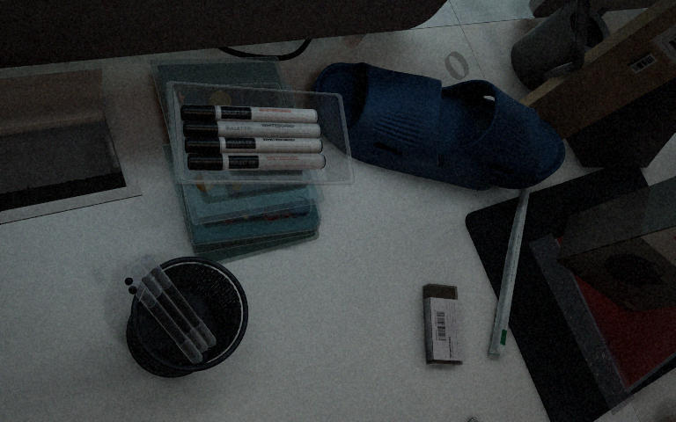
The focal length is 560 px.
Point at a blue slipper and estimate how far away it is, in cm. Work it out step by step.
Position in the image: (392, 120)
Opposite edges: (394, 170), (417, 74)
Span in pixels = √((417 - 394)² + (170 - 74)²) = 99 px
Real span ≈ 11.7 cm
Depth = focal length × real span / span in pixels = 560 × 11.7 / 99 = 66.2 cm
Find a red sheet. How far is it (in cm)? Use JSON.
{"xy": [616, 368], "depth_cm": 72.5}
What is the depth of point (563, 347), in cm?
70.6
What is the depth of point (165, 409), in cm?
50.8
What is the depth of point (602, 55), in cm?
65.6
